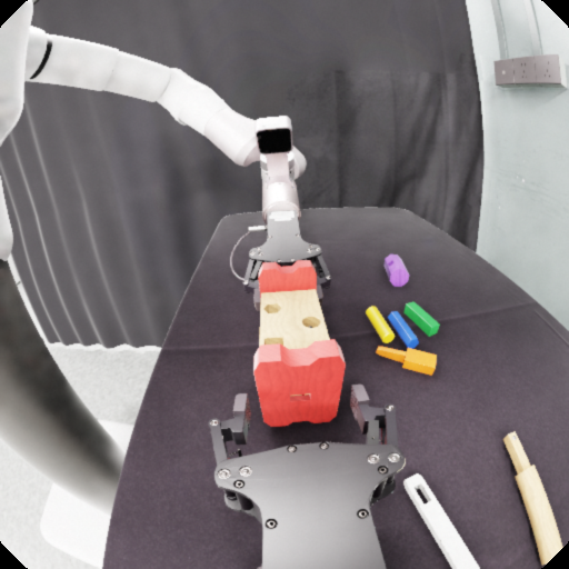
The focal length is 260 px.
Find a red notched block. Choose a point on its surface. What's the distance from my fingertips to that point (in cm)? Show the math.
Where the fingertips would meet: at (300, 402), depth: about 16.6 cm
Red notched block: at (276, 395), depth: about 17.7 cm
Forward = object depth - fingertip depth = 17.7 - 16.6 = 1.1 cm
Right of the fingertips: about -1.7 cm
Down from the fingertips: about -0.1 cm
Straight-line distance = sqrt(forward^2 + right^2 + down^2) = sqrt(1.1^2 + (-1.7)^2 + (-0.1)^2) = 2.0 cm
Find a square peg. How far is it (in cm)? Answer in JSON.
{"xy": [429, 325], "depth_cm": 27.8}
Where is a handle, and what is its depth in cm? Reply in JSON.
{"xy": [519, 453], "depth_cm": 12.2}
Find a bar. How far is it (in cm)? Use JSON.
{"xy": [440, 523], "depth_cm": 10.2}
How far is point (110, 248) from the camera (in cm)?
102.3
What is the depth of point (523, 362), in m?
0.22
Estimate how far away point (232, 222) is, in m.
0.70
